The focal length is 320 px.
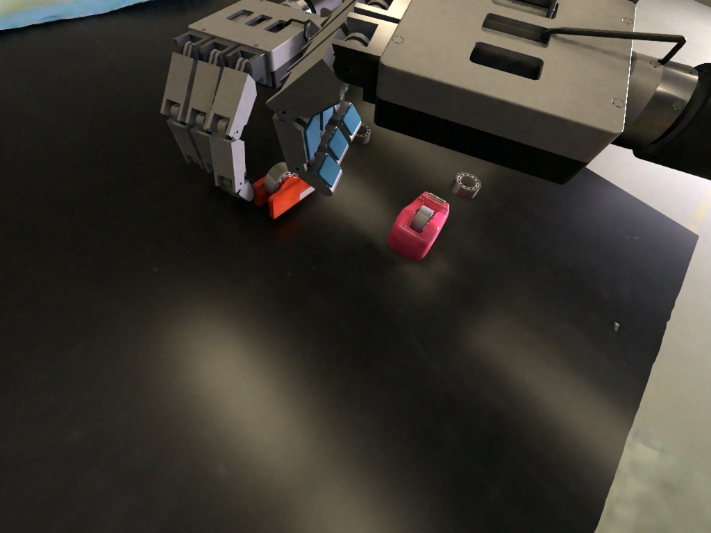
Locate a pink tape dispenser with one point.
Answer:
(416, 245)

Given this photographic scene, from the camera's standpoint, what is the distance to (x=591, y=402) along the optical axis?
350 mm

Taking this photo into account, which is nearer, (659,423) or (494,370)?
(494,370)

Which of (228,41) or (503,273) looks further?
(503,273)

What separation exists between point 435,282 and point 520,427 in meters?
0.177

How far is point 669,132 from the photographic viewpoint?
6.30 inches

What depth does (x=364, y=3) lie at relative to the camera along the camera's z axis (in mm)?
187

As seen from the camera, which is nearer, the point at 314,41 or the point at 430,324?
the point at 314,41

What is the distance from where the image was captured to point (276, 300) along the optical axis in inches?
14.15

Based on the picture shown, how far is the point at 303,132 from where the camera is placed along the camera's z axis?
22.3cm

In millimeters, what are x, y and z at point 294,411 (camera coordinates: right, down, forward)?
(-58, 139, 303)

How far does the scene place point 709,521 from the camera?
993 mm

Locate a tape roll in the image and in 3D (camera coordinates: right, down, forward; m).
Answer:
(462,189), at (0.161, -0.116, 0.478)

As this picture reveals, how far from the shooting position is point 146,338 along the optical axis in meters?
0.319

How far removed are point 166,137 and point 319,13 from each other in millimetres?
275

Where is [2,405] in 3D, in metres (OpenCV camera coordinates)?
(-0.304, 0.120, 0.274)

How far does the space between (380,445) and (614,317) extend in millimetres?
349

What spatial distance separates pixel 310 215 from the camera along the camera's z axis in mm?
431

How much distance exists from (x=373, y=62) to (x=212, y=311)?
0.288 meters
